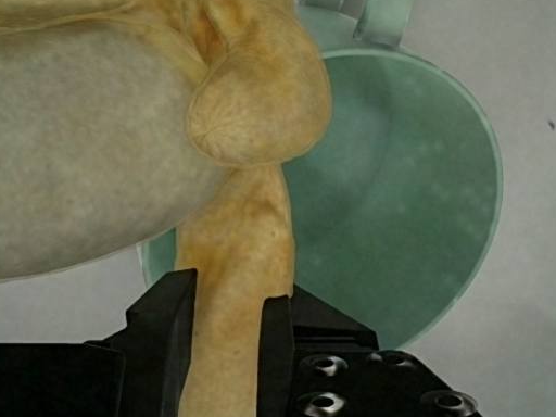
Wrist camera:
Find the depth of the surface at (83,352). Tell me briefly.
Around 5.0 in.
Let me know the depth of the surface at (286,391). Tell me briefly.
The camera is 4.8 in from the surface at (286,391).
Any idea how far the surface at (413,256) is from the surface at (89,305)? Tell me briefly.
It comes to 5.5 in.
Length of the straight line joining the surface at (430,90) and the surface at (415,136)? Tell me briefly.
Approximately 1.4 in.
